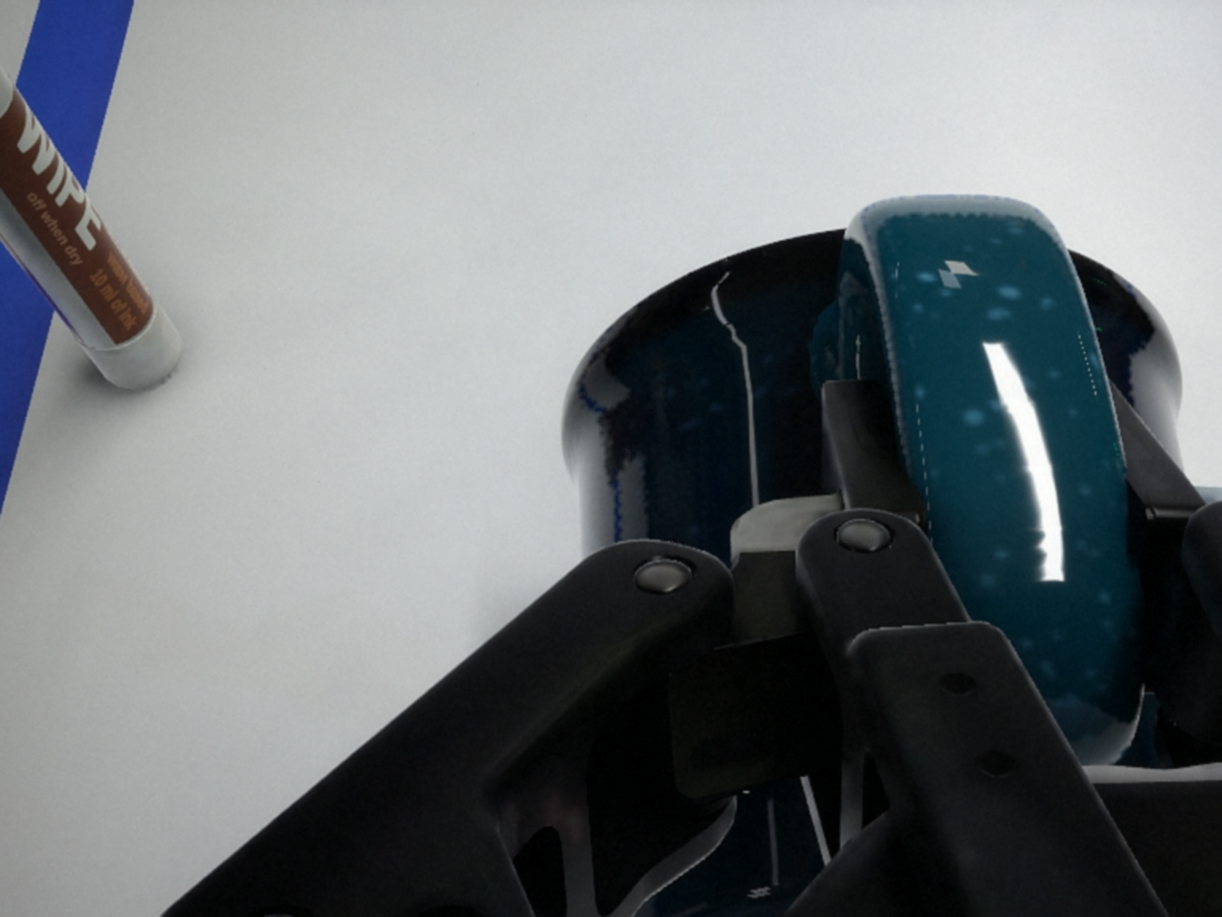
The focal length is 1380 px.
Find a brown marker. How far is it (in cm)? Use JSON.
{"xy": [120, 314], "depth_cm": 28.0}
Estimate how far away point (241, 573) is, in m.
0.28
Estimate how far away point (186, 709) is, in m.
0.27
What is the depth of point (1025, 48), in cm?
35.1
